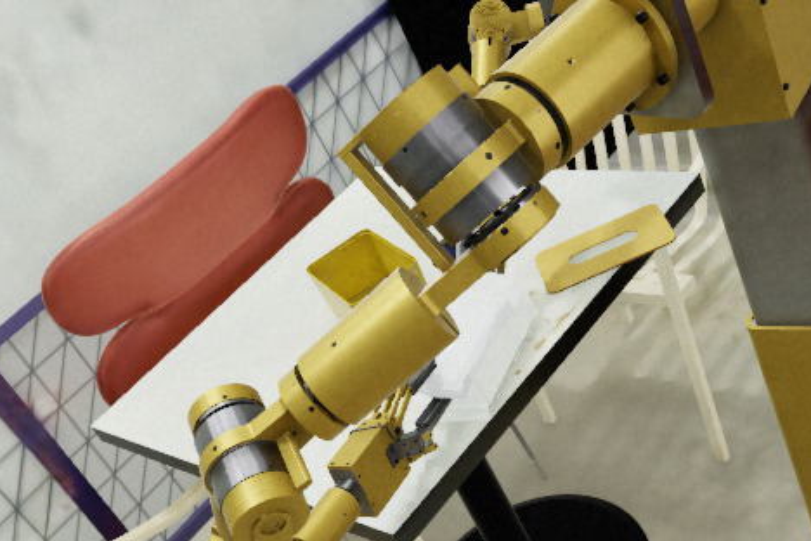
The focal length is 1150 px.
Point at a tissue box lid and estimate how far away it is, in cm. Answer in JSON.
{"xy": [655, 234], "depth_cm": 172.4}
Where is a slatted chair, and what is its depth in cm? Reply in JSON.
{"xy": [655, 293], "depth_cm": 220.2}
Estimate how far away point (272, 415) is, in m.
1.037
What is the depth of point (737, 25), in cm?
108.9
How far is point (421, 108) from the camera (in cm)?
93.5
